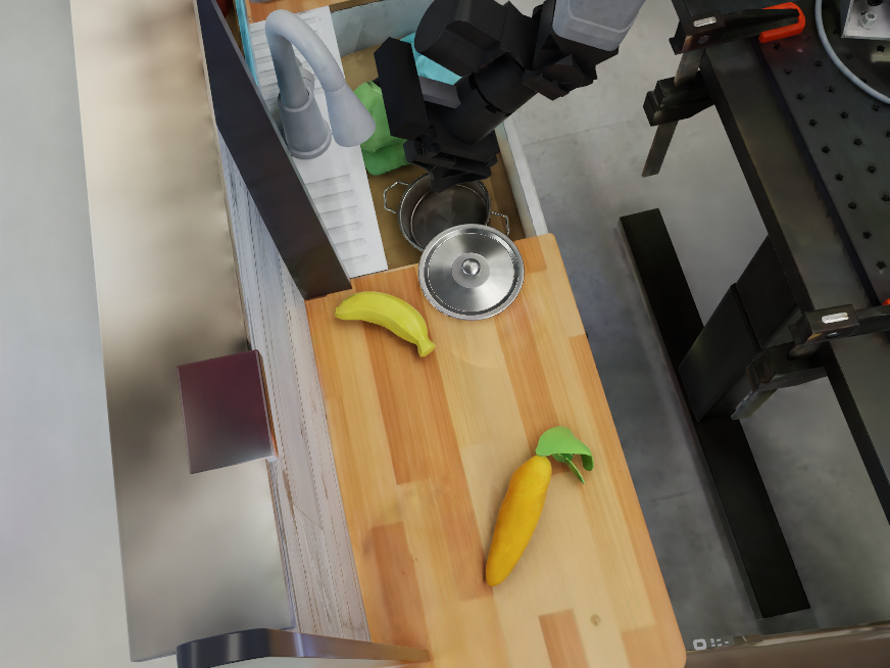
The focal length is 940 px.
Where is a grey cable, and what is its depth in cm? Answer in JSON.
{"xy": [830, 49], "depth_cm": 76.1}
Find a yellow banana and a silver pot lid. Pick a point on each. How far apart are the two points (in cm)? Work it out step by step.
Yellow banana: pixel (406, 327), depth ~ 84.5 cm
Silver pot lid: pixel (460, 273), depth ~ 88.4 cm
Offset across the image ~ 7.2 cm
Depth offset = 88.4 - 84.5 = 3.9 cm
Total distance = sqrt(offset across the image**2 + depth offset**2) = sqrt(7.2**2 + 3.9**2) = 8.2 cm
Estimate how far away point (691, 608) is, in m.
1.282
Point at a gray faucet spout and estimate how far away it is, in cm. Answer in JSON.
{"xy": [345, 116], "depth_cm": 78.4}
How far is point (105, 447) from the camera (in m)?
1.462
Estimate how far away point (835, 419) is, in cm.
135.6
